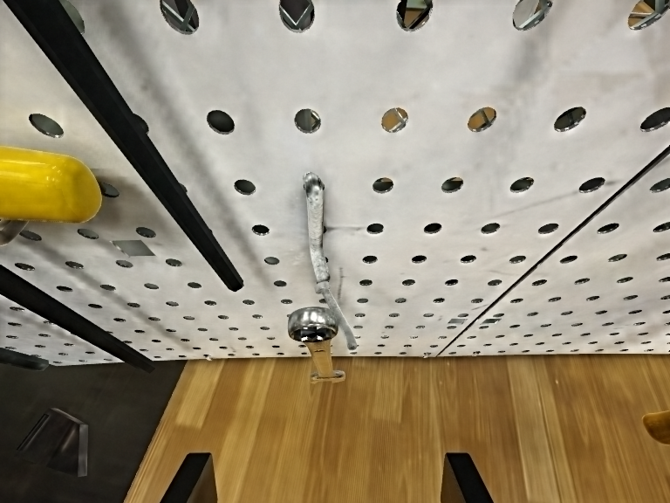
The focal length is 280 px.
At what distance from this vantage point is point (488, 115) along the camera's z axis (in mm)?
547

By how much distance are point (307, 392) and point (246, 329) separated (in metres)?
0.11

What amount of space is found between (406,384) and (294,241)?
230 millimetres

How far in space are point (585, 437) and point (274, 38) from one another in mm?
387

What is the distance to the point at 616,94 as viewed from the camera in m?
0.07

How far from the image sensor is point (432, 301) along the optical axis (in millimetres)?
188

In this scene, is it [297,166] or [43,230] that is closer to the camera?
[297,166]

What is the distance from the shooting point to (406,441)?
262 millimetres

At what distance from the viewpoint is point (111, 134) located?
0.203 feet

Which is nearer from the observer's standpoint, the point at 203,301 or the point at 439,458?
the point at 203,301

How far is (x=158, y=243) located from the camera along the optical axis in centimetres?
13.0

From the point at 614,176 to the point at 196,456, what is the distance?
16.6 cm

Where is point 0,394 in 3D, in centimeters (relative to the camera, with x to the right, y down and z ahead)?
(-114.2, 48.7, 95.7)

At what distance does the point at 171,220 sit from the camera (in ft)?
0.39

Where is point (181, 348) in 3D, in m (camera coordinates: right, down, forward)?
(-0.148, 0.093, 0.269)

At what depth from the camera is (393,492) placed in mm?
242

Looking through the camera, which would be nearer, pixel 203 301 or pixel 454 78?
pixel 454 78

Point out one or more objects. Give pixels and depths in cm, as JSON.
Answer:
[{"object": "wrench", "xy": [319, 337], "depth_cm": 12.1}]
